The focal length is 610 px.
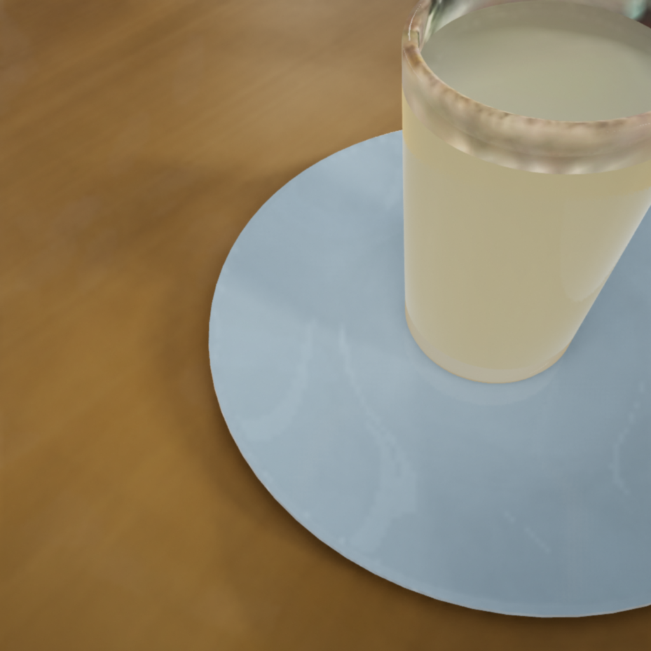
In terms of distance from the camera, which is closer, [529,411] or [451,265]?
[451,265]

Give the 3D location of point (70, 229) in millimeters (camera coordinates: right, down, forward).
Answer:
(-92, -35, 218)

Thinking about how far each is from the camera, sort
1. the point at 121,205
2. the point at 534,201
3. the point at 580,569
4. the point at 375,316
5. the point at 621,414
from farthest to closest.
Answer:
the point at 121,205, the point at 375,316, the point at 621,414, the point at 580,569, the point at 534,201

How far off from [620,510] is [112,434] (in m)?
0.131

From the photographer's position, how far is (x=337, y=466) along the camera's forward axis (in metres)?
0.149

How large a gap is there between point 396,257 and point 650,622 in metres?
0.117

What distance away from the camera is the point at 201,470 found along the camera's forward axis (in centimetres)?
16.2

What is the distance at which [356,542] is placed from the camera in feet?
0.432

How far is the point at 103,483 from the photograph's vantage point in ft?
0.530

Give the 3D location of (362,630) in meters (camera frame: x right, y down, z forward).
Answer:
(0.008, 0.069, 0.137)

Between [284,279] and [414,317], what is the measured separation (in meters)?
0.044

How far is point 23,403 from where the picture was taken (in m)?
0.178

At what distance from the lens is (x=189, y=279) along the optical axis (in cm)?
20.1

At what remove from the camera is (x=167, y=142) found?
0.797ft

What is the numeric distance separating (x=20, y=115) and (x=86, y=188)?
0.207 ft

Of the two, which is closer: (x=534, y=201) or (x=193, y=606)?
(x=534, y=201)

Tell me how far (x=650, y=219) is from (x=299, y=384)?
0.120 metres

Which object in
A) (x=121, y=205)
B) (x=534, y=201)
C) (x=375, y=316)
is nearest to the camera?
(x=534, y=201)

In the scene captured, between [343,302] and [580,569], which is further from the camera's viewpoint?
[343,302]

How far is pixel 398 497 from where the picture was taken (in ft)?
0.473

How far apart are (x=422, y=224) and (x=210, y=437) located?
83mm

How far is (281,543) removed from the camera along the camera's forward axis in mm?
149

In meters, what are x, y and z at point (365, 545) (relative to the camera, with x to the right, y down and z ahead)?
(0.009, 0.048, 0.131)
